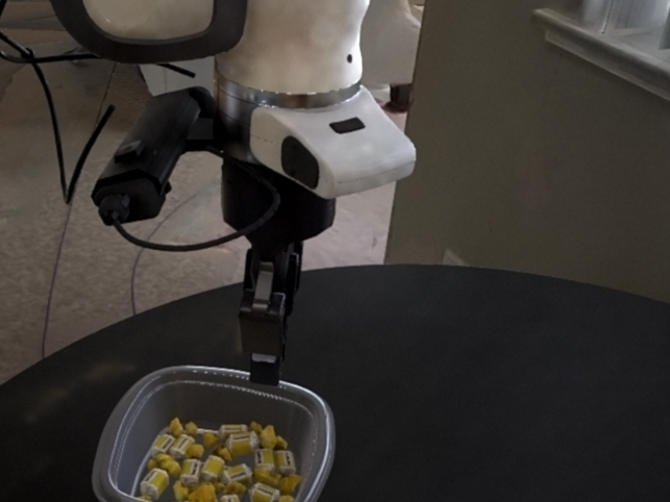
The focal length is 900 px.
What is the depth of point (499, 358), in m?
0.882
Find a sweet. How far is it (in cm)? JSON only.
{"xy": [236, 442], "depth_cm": 74.0}
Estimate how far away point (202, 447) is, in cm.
73.8
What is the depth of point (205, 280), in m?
2.284
